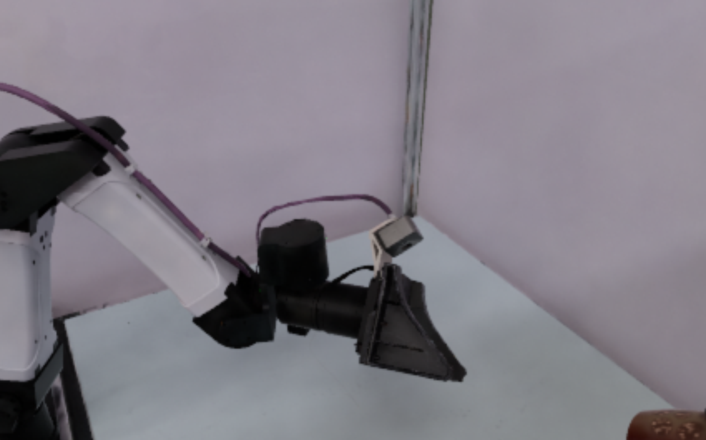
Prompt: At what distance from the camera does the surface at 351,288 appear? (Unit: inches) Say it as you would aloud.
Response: Twenty-four inches.

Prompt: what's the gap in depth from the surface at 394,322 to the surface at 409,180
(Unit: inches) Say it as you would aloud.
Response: Twenty-seven inches.

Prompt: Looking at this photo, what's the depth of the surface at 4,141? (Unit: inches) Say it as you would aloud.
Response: Twenty-one inches.

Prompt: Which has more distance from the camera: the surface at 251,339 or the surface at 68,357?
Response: The surface at 68,357.

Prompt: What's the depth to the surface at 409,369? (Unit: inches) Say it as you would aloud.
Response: Twenty-one inches.

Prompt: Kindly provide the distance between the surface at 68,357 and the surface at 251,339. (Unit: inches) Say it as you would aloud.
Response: Seventeen inches.

